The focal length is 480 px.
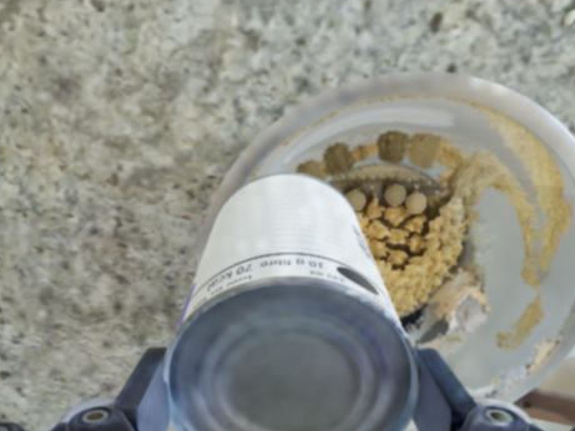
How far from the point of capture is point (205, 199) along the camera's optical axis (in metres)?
0.352

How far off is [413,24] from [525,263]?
0.561ft

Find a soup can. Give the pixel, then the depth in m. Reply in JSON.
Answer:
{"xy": [308, 400], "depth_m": 0.138}

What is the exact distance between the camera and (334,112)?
262 millimetres

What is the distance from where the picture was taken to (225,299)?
4.98 inches

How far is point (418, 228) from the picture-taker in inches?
13.60

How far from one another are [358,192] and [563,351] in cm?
16.7

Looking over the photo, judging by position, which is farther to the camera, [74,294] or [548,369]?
[74,294]

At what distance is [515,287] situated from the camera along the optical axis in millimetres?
334

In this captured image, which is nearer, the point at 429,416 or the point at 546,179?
the point at 429,416

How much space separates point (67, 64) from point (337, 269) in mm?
269

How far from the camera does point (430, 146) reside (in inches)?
12.82

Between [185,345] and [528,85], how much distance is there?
294 mm

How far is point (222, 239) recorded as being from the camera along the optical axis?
17.0 centimetres

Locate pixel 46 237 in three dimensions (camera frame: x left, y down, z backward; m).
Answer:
(0.181, 0.020, -0.361)

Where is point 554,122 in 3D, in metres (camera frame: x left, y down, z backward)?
(-0.136, -0.044, -0.257)

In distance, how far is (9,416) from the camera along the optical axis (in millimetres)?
413

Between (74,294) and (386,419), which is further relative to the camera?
(74,294)
